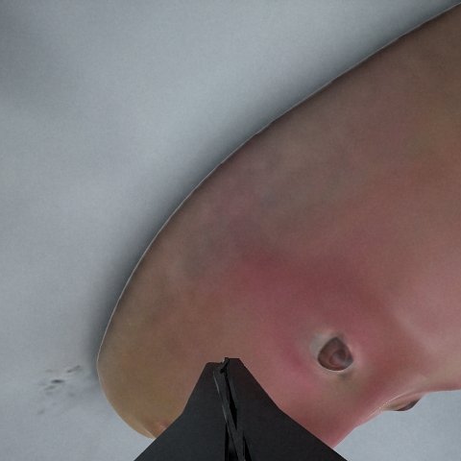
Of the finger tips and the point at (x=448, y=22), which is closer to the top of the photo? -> the point at (x=448, y=22)
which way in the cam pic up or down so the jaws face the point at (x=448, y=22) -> up
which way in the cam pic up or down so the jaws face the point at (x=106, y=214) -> up
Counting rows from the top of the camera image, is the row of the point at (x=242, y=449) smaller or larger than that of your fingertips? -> larger
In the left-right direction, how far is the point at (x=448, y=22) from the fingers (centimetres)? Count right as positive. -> +5.7
